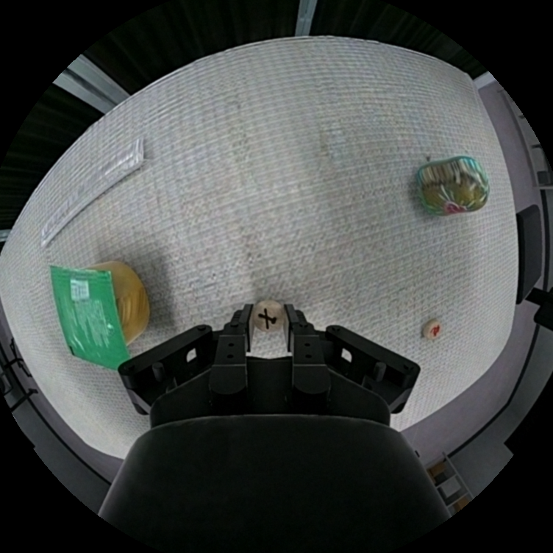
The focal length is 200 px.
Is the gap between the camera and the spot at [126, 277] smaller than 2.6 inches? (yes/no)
No.
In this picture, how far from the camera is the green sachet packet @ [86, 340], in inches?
Approx. 4.7 inches.
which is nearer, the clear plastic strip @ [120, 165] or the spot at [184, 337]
The spot at [184, 337].
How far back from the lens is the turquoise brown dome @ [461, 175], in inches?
Approx. 4.1 inches.
